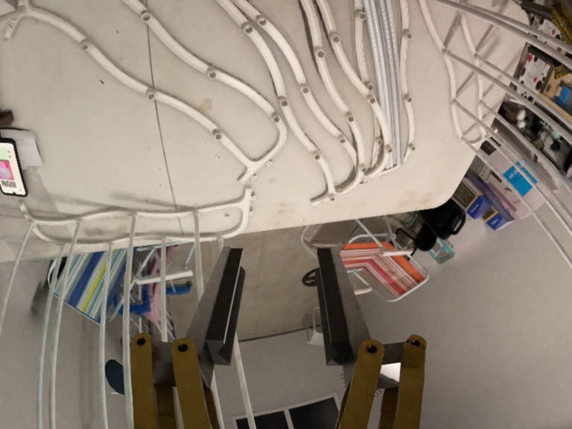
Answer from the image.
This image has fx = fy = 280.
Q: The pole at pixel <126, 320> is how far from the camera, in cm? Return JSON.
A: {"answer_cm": 41.2}
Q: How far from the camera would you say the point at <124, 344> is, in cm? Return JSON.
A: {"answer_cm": 38.0}
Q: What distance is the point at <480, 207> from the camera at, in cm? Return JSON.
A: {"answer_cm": 146.9}
